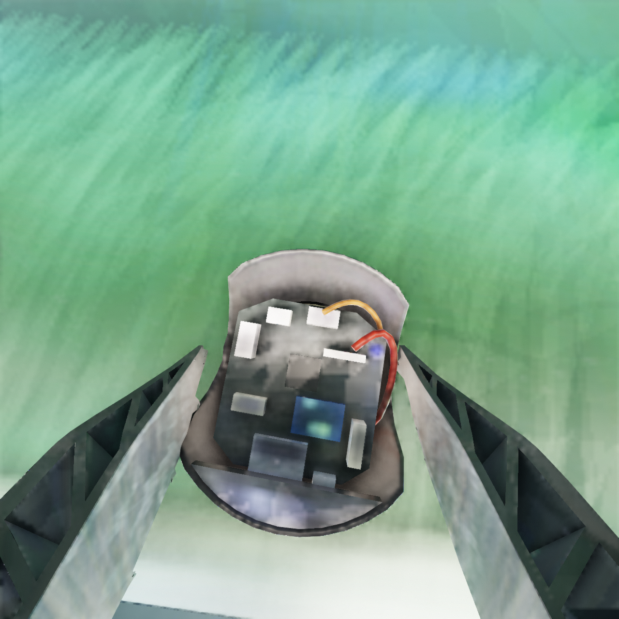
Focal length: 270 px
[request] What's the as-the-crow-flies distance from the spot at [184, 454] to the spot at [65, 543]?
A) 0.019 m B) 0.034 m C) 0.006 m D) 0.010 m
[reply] B
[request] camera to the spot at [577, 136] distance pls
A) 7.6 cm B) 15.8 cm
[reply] B
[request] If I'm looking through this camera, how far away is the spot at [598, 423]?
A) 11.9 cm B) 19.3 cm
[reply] A
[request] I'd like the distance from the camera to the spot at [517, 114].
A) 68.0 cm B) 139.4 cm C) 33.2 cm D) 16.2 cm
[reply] D
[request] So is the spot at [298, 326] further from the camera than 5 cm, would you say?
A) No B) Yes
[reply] B
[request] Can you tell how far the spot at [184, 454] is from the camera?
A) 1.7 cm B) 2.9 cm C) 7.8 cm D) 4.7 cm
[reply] C
